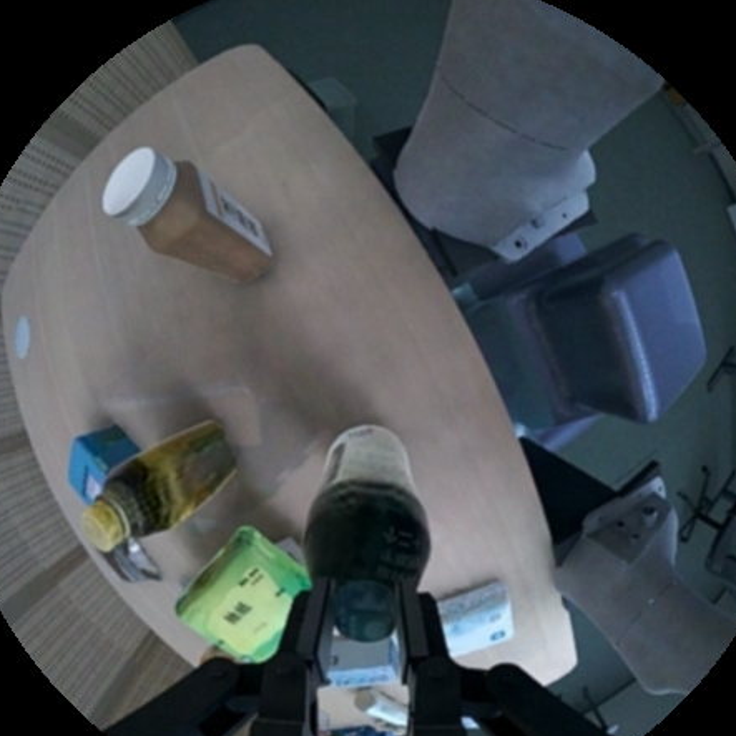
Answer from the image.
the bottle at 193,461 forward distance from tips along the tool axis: 4.4 in
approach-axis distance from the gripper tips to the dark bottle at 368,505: 1.3 in
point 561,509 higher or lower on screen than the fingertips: higher
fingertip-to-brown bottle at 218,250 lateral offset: left: 4.1 in
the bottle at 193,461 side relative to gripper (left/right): left
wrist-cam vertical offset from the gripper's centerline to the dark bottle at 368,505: up: 1.1 in
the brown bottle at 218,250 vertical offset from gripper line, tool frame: up: 6.5 in
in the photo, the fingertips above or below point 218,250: below
